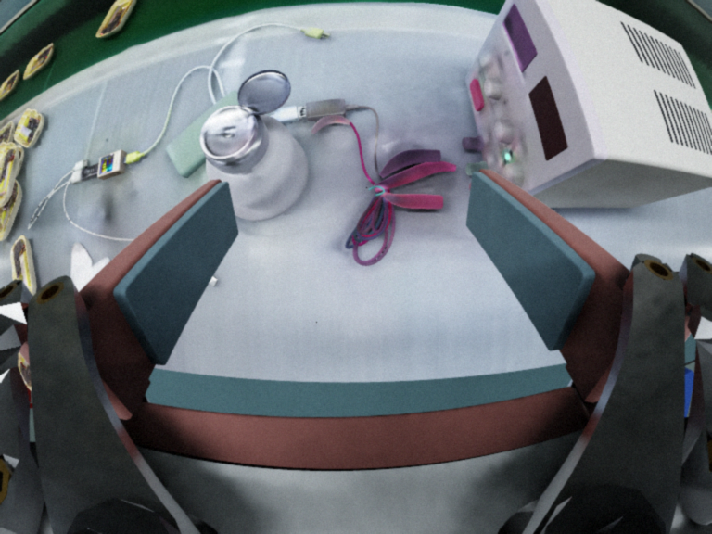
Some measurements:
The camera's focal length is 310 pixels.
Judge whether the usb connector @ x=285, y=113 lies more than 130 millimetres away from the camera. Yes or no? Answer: Yes.
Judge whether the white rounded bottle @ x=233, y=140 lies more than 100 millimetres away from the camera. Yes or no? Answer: Yes.
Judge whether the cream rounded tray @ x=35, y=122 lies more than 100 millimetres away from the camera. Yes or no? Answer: Yes.
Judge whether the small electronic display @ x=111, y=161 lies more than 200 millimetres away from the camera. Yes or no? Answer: Yes.
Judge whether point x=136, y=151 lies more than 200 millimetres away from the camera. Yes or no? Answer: Yes.
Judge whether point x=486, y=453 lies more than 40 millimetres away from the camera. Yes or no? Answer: No.
